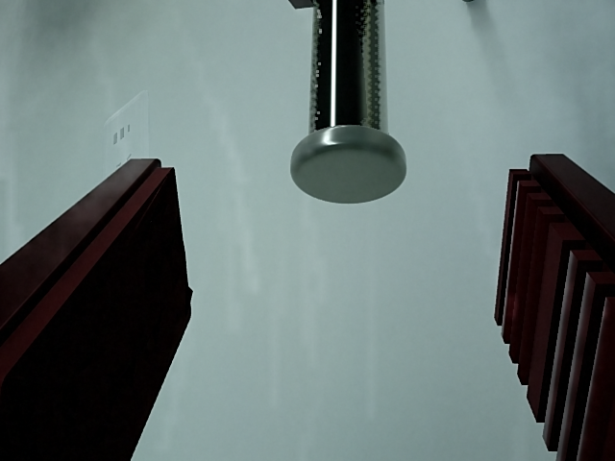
Query: Is pixel <419, 278> further away from the camera than the silver metal pin near <344, 49>?
Result: yep
Query: What depth would a depth sensor at the camera report for pixel <135, 225>?
Result: 6.2 cm
Query: Compute the depth of pixel <302, 249> in camera coordinates.
Result: 42.6 cm
Query: Say the depth of pixel <261, 152>.
Result: 48.6 cm
